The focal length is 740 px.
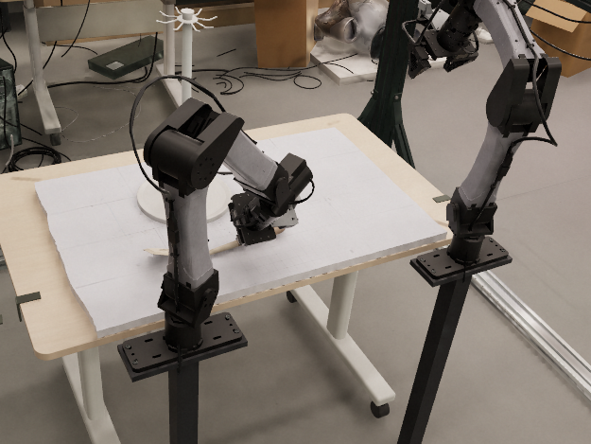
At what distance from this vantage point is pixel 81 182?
1.655 meters

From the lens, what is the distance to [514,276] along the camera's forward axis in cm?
256.3

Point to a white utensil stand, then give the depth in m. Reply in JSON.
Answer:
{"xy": [186, 13], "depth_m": 1.372}

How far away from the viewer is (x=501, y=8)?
1298 mm

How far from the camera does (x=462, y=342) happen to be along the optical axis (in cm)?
227.9

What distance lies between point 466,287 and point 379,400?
0.522m

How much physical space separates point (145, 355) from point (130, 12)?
7.464ft

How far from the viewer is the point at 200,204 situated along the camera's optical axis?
3.601ft

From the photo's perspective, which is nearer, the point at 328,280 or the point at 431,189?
the point at 431,189

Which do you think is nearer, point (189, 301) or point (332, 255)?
point (189, 301)

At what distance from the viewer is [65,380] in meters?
2.016

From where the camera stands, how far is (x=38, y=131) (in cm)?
304.4

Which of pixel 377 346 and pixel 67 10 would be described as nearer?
pixel 377 346

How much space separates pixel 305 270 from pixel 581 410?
1105mm

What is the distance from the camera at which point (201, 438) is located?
74.94 inches

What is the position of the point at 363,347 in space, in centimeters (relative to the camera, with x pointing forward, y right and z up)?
(222.0, 20.6, -38.0)

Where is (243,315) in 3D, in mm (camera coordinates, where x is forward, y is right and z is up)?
(2283, -162, -291)

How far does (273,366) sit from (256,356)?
0.062 metres
